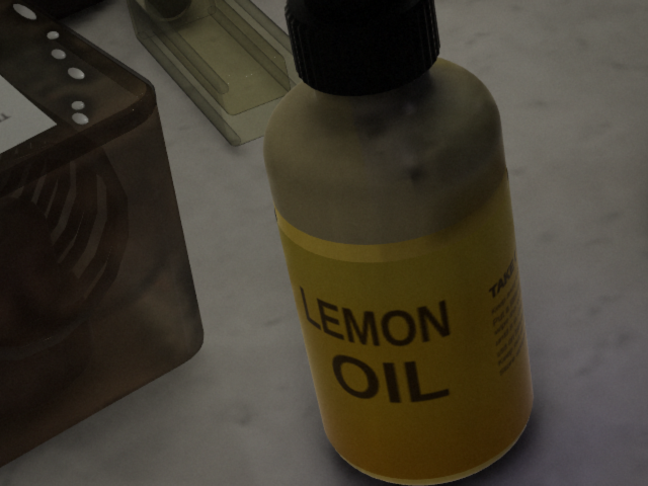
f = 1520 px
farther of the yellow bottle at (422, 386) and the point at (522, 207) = the point at (522, 207)
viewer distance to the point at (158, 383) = 14 inches
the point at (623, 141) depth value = 16 inches
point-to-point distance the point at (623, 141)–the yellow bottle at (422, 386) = 6 inches
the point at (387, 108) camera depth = 11 inches
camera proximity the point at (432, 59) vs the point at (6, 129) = the point at (432, 59)
